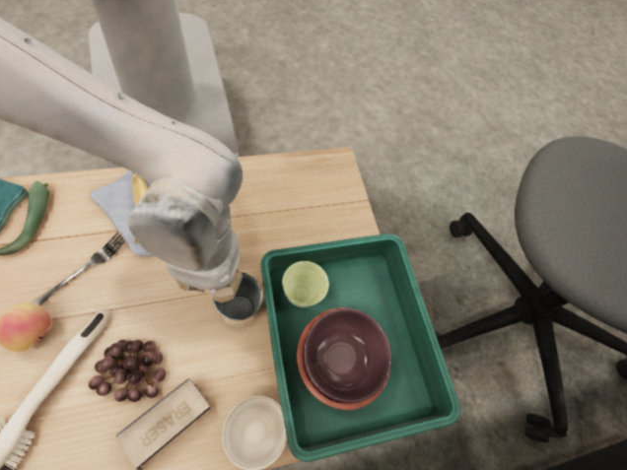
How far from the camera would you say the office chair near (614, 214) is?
0.875 meters
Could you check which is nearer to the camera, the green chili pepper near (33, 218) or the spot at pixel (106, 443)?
the spot at pixel (106, 443)
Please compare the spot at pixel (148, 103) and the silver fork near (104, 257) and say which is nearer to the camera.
the silver fork near (104, 257)
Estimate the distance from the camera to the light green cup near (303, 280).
0.775 meters
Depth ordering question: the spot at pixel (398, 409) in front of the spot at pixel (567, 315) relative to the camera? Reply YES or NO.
YES
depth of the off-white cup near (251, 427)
0.660 meters
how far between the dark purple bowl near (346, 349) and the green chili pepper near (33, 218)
0.610 meters
